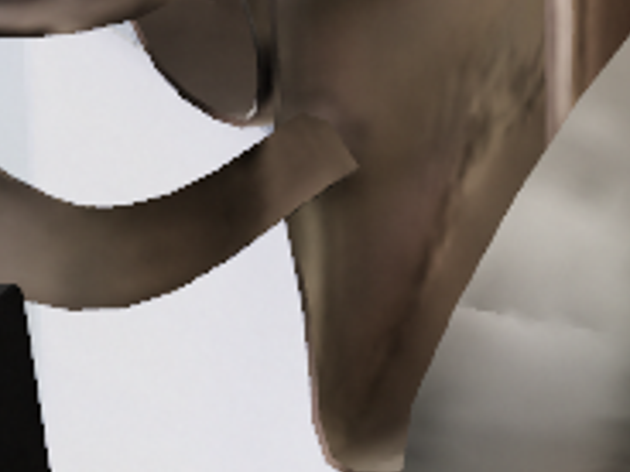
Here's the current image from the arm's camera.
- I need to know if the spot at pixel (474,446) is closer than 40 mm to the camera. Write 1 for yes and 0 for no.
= 0
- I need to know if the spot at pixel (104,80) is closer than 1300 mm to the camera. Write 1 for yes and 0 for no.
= 1
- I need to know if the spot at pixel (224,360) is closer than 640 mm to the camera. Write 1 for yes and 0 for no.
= 0
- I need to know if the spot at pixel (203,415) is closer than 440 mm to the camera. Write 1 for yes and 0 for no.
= 0
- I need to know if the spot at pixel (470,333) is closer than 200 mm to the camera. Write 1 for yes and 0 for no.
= 1
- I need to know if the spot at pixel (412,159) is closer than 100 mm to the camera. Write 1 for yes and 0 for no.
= 0
